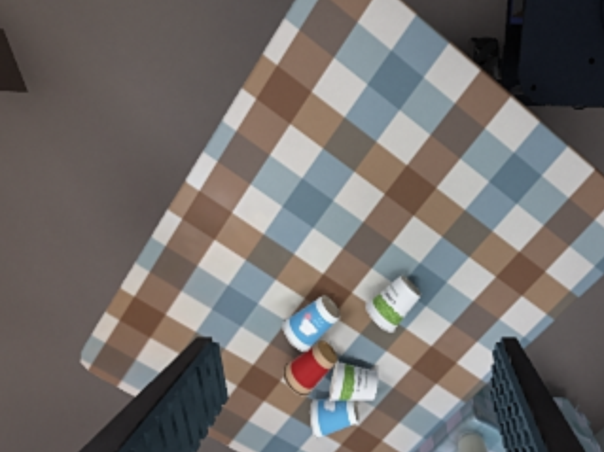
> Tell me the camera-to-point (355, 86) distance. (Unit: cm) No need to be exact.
56 cm
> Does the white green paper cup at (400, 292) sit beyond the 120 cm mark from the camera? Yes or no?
no
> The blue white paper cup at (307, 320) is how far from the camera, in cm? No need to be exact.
66 cm
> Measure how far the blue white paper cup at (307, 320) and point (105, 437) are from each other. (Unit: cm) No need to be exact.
58 cm
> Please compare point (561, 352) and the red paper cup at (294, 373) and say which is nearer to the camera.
the red paper cup at (294, 373)
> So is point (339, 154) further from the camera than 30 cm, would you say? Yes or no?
yes
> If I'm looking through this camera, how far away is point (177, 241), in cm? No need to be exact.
74 cm
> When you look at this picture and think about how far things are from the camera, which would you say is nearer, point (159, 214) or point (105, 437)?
point (105, 437)
